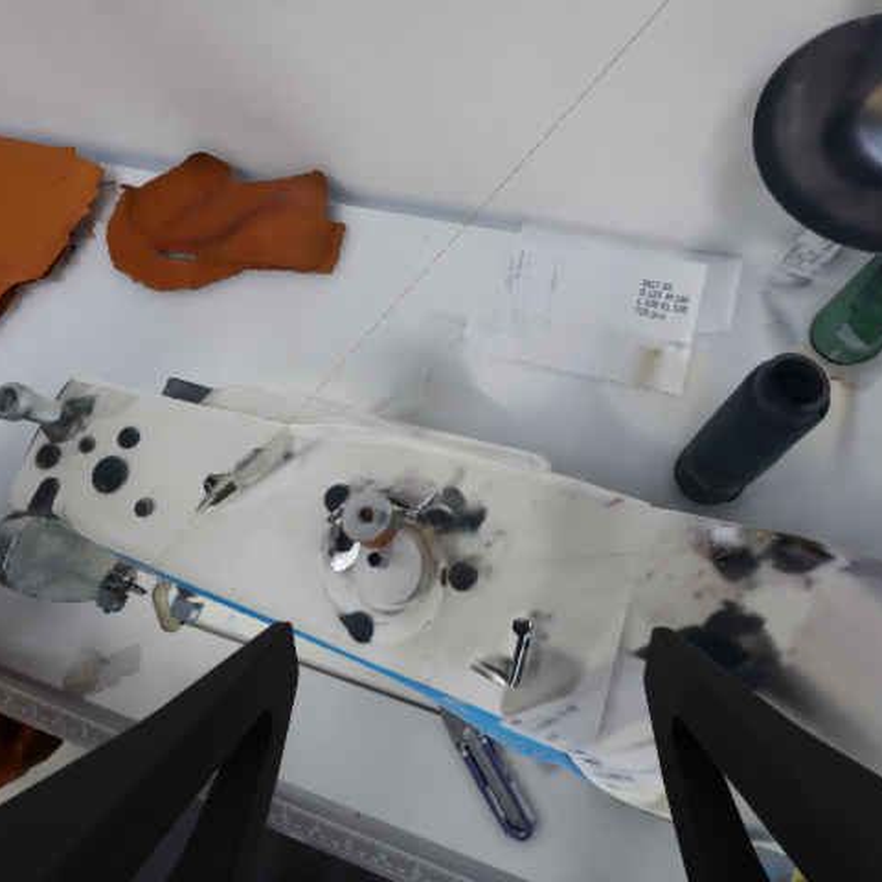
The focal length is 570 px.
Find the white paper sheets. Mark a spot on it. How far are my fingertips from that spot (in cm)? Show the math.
Where the fingertips would meet: pixel (471, 649), depth ≈ 10.8 cm
White paper sheets: pixel (609, 316), depth ≈ 47.9 cm
Forward = object depth - fingertip depth = 47.9 - 10.8 = 37.1 cm
Right of the fingertips ≈ 12.2 cm
Down from the fingertips ≈ -14.4 cm
Total distance = √(forward² + right² + down²) = √(37.1² + 12.2² + (-14.4)²) = 41.6 cm
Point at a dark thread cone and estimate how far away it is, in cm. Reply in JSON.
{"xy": [787, 386], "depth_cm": 26.2}
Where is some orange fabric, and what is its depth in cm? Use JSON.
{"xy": [296, 204], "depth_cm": 54.1}
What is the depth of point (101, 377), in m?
0.534
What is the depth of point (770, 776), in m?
0.066
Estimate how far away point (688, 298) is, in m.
0.474
